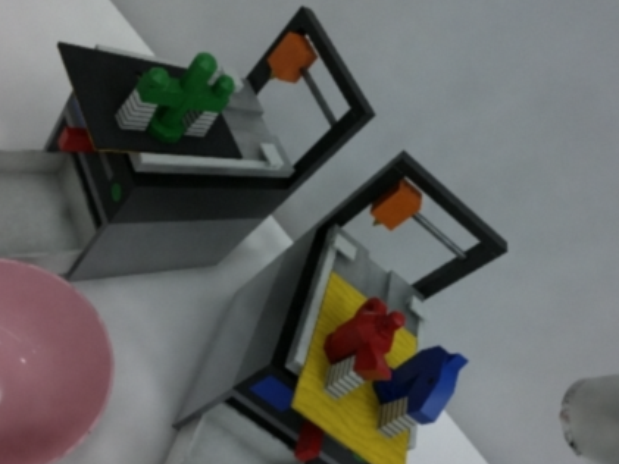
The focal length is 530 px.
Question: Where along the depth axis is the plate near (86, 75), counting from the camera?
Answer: 368 millimetres

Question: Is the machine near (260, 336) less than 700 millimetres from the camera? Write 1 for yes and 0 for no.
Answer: 1

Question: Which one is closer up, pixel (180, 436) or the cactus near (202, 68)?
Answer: the cactus near (202, 68)

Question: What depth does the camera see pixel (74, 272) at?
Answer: 448 millimetres

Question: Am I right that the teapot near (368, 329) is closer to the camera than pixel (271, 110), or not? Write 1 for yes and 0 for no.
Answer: 1

